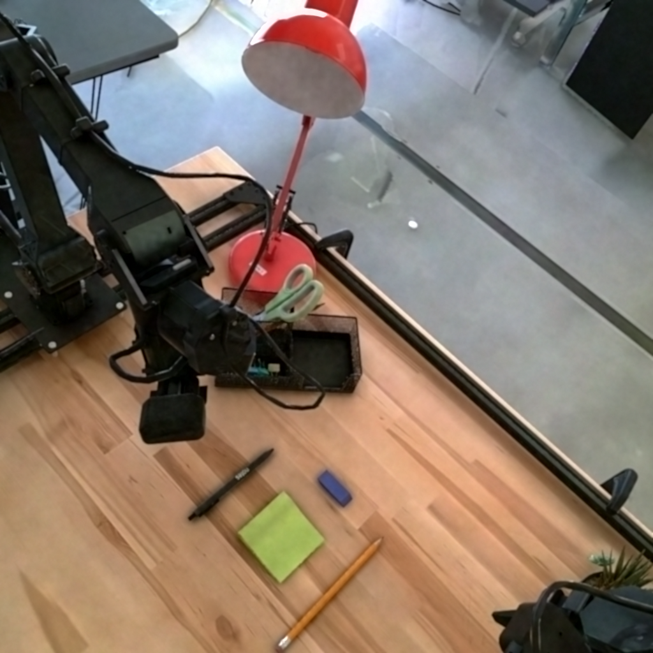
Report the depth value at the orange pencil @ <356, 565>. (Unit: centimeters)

78.8 centimeters

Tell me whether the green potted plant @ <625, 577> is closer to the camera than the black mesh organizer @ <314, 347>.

Yep

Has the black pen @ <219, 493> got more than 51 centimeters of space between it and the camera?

Yep

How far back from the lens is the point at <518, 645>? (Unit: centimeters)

48.6 centimeters

